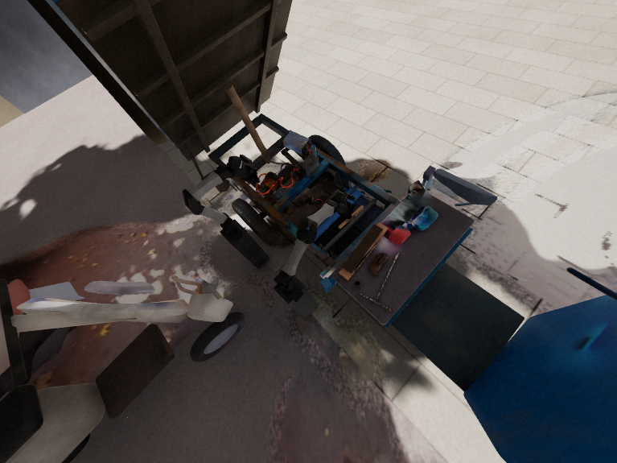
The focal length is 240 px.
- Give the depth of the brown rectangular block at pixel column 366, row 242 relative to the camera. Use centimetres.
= 127
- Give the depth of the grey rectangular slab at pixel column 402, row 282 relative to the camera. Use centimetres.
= 118
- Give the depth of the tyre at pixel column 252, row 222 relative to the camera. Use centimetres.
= 181
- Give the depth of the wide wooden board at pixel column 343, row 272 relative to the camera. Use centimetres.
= 124
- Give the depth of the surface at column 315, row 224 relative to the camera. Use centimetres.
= 121
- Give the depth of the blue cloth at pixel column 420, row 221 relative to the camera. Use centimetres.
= 125
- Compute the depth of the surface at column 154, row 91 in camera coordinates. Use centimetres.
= 107
